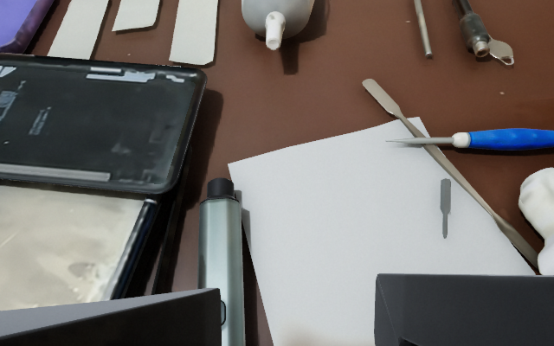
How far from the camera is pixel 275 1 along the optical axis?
0.660 ft

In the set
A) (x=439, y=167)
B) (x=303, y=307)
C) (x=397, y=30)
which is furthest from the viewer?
(x=397, y=30)

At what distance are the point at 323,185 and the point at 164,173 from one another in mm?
71

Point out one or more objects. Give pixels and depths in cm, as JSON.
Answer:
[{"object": "black phone back cover", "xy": [154, 114], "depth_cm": 17.9}, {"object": "blue screwdriver", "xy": [477, 142], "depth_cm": 17.4}]

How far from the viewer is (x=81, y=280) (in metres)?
0.141

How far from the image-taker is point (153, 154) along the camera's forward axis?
6.56 inches

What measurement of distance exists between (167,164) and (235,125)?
0.046 metres

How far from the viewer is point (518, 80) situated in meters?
0.208

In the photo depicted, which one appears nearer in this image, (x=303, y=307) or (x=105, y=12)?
(x=303, y=307)

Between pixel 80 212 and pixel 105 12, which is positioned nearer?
pixel 80 212

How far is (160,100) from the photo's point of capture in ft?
0.602

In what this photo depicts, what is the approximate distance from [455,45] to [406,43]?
29 millimetres

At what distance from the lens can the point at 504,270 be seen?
149mm

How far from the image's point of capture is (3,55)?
0.647 ft

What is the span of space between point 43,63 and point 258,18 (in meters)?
0.116

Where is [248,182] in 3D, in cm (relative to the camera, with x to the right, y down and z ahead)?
(-1.3, 0.4, 17.3)

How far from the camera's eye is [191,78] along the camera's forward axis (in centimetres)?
19.1

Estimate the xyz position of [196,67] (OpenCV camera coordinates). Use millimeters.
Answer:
(-47, -62, 218)
